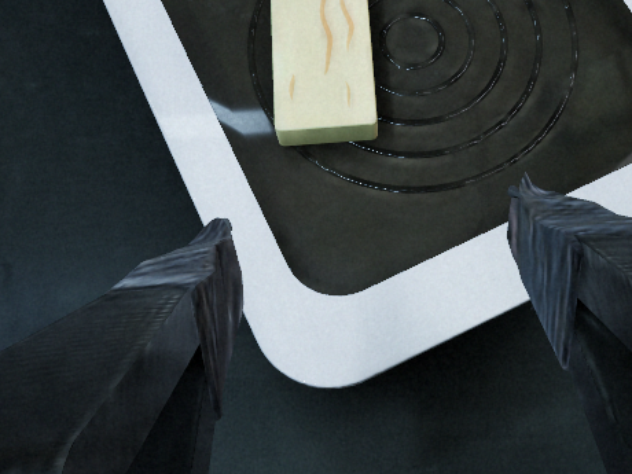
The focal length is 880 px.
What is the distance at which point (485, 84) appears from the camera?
0.228 m

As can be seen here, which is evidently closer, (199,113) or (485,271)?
(485,271)

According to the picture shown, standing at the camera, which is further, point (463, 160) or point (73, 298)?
point (73, 298)

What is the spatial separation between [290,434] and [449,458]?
0.140 feet

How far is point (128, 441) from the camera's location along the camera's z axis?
0.304 ft

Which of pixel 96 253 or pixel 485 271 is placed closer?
pixel 485 271

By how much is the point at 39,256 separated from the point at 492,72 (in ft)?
0.456

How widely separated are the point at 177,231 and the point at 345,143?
0.203 feet

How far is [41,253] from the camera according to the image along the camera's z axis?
259mm

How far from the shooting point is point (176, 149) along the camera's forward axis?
0.229 metres

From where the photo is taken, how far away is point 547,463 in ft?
0.747

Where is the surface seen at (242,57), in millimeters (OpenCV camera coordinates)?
(-20, -48, 237)

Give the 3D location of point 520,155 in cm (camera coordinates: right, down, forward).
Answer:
(5.2, -2.1, 22.0)

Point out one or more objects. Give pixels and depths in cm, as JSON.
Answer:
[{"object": "toy omelette slice", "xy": [331, 89], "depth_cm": 21.9}]

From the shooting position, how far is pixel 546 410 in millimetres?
232

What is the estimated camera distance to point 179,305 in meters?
0.115

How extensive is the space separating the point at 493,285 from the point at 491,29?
0.235 feet

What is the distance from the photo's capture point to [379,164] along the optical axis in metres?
0.223
